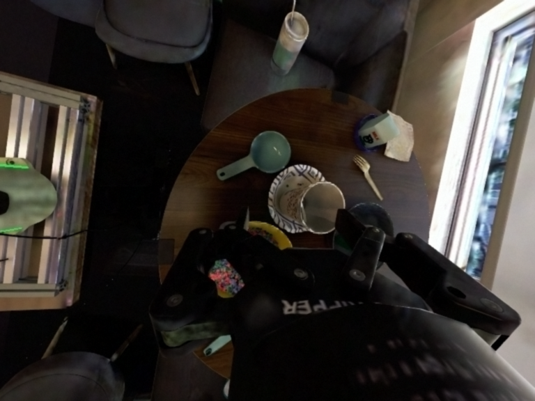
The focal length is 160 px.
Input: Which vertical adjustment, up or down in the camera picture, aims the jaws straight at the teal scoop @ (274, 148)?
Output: Up.
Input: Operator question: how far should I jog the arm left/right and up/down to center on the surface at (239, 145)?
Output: 80 millimetres left; 54 millimetres up.
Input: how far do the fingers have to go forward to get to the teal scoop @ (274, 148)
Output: 218 millimetres.
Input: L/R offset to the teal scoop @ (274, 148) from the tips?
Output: 5 millimetres left.
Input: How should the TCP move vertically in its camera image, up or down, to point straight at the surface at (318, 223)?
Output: Down.
